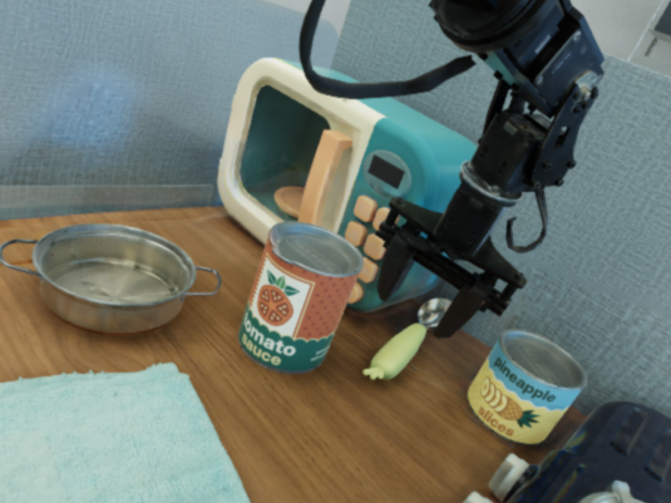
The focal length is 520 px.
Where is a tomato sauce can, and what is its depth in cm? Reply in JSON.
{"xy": [280, 299], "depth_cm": 32.7}
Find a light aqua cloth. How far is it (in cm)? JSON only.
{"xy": [45, 502], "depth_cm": 22.3}
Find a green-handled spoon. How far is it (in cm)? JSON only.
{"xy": [393, 353], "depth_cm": 39.0}
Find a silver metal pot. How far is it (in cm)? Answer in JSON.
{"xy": [147, 281], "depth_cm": 38.7}
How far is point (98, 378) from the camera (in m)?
0.292
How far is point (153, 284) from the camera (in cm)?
38.7
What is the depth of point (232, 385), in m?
0.330
